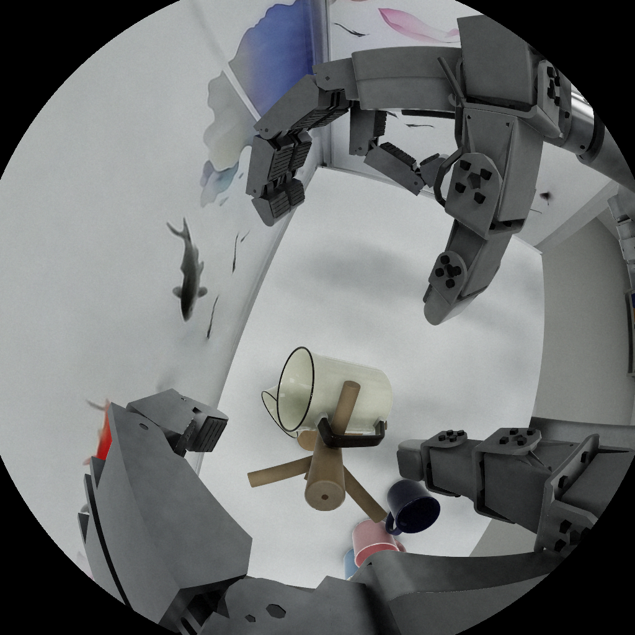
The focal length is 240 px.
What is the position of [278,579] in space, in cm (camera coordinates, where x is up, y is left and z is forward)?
(-62.7, 9.4, 31.4)

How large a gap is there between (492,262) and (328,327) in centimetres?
37.7

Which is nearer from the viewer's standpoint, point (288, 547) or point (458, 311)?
point (458, 311)

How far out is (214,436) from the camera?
0.11 meters

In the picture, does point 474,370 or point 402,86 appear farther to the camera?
point 474,370

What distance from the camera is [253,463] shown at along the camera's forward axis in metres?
0.40

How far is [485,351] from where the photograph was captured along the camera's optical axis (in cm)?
42.0

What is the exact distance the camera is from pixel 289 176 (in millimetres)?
188

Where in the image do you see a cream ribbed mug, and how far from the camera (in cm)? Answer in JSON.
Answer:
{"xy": [319, 385], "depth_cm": 18.6}

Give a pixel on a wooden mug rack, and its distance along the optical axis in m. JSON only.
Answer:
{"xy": [328, 472], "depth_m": 0.124}

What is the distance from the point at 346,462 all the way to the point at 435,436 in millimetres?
351

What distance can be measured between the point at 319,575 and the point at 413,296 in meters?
0.68

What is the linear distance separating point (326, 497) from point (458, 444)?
7.9 centimetres

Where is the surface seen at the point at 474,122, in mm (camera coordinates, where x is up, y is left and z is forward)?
(65, -52, 48)

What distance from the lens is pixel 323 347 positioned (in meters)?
0.44

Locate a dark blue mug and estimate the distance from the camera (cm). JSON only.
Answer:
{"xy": [405, 500], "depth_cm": 29.2}

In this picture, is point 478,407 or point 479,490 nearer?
point 479,490

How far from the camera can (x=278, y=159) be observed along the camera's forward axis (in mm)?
139

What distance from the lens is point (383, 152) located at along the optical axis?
0.15 metres

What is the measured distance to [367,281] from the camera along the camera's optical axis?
0.47m
